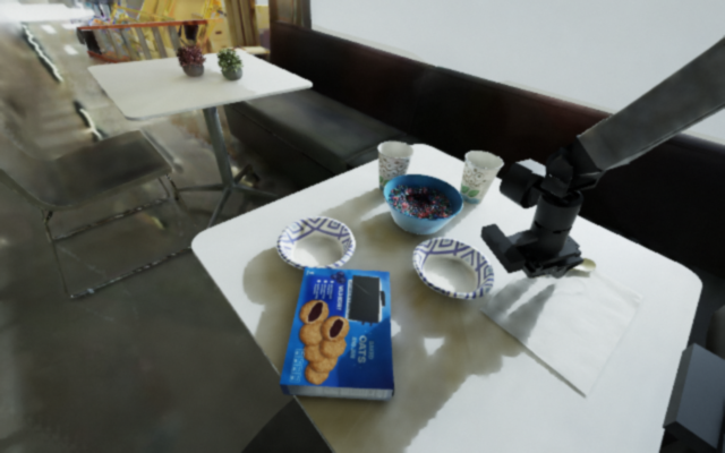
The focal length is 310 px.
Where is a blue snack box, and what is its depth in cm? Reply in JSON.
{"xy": [348, 326], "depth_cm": 45.4}
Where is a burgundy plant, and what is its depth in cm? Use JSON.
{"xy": [190, 63], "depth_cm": 137.2}
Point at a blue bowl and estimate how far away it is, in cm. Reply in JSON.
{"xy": [421, 228], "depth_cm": 65.2}
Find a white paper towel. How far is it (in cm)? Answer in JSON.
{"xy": [555, 327], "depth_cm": 52.1}
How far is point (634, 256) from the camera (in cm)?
67.4
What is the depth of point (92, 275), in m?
1.470
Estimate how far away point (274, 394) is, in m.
1.119
